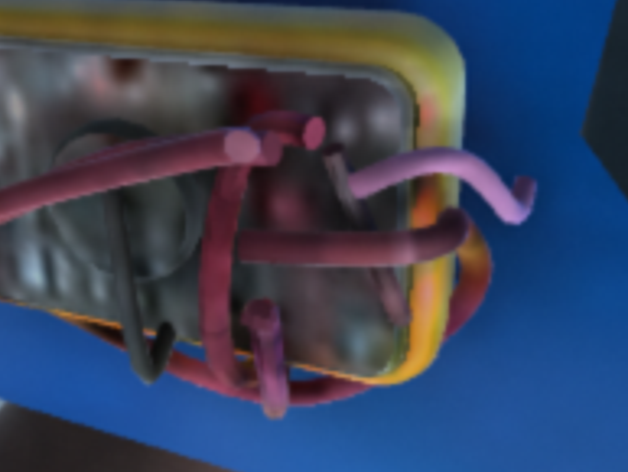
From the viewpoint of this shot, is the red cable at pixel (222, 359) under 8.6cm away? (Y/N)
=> N.
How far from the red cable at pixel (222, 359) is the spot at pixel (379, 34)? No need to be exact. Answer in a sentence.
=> The distance is about 8cm.
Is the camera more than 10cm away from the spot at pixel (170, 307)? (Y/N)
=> Y.
